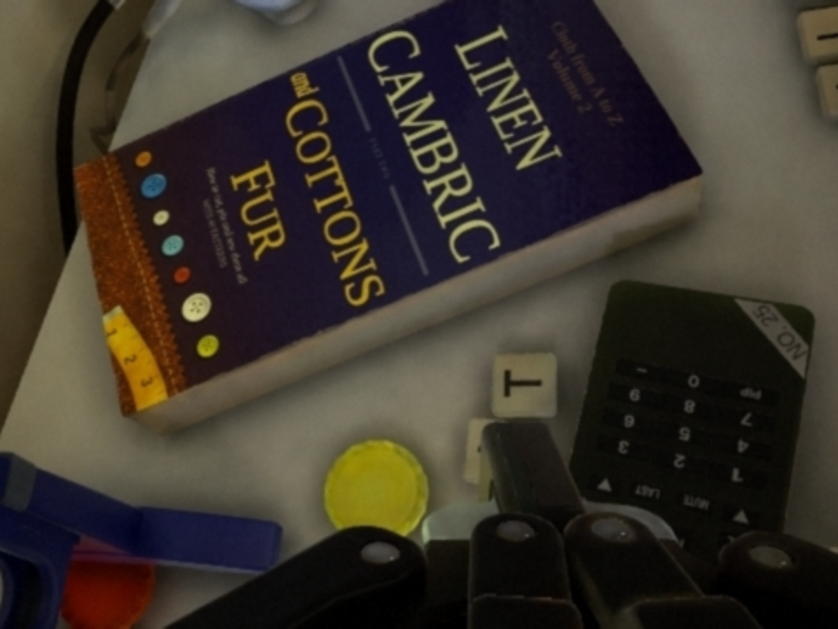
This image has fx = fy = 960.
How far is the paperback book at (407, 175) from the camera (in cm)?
30.9
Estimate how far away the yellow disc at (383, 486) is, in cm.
30.1
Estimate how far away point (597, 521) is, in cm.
12.8
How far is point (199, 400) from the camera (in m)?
0.311
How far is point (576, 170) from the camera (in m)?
0.293
